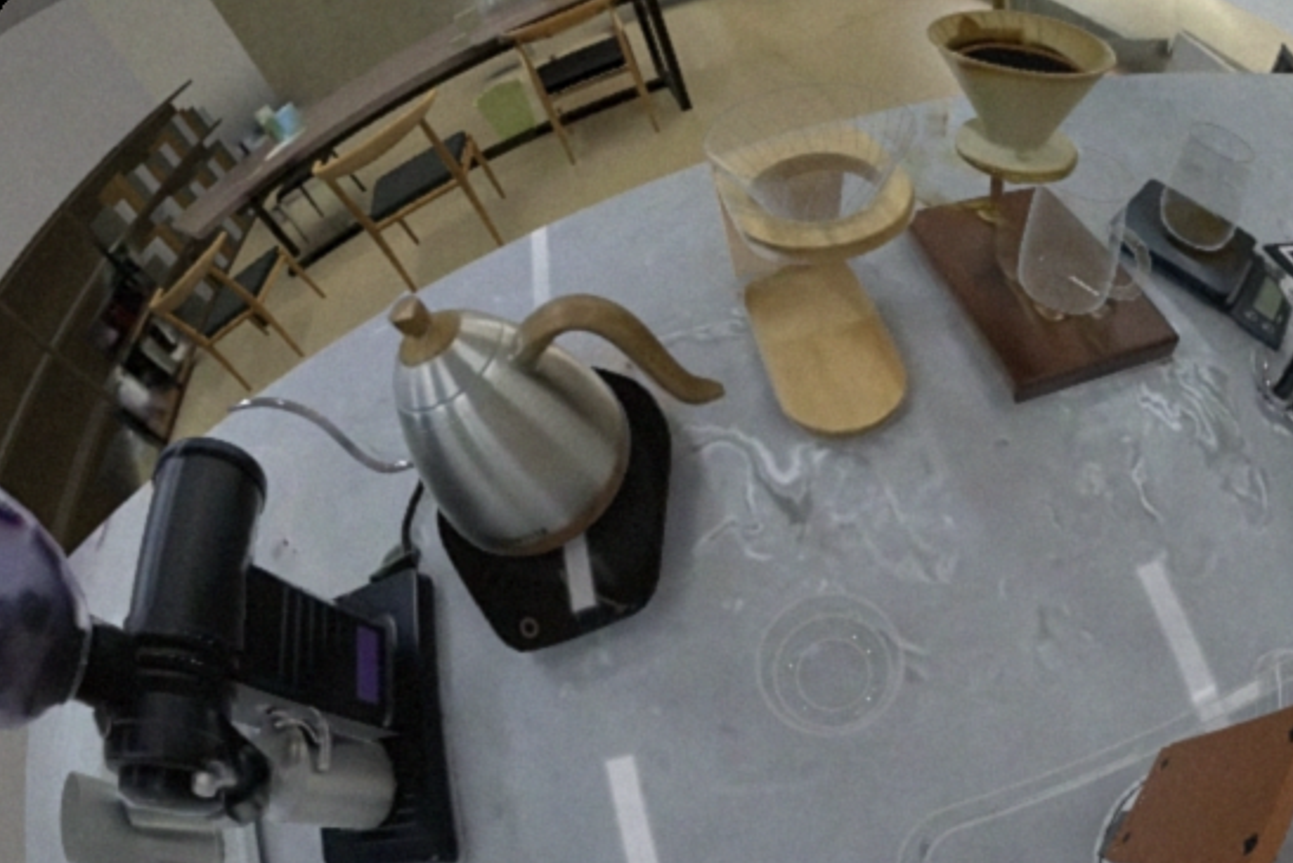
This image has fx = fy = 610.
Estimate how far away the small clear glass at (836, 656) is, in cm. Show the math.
Real size ≈ 8.4 cm
Edge pixels: (777, 716), (883, 610)
Apparent size = √((883 - 777)² + (716 - 610)²) = 150 px
Distance from the camera = focal length × real size / apparent size = 610 × 8.4 / 150 = 34.2 cm
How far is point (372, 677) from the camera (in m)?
0.371
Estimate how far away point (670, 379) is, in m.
0.345
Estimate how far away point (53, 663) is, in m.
0.139
